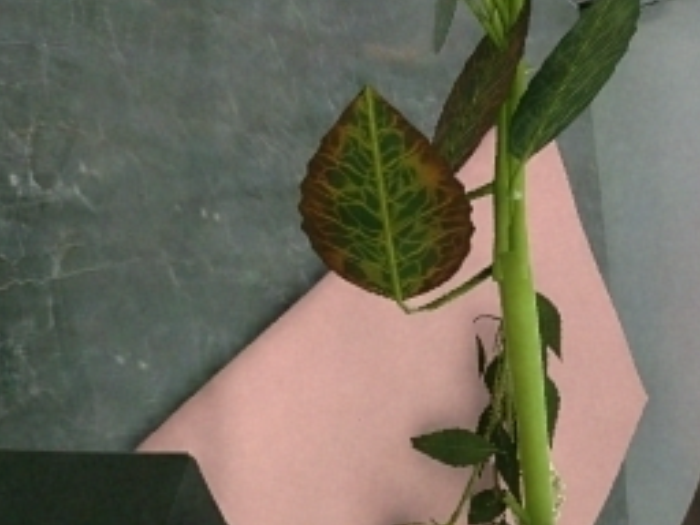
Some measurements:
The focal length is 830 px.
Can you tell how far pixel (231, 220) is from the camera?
about 36.5 cm
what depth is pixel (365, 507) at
about 38.2 cm
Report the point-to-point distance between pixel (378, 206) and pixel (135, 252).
about 20.9 cm
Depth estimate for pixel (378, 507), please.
about 39.0 cm
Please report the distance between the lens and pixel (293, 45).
about 41.5 cm
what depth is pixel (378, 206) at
about 13.6 cm
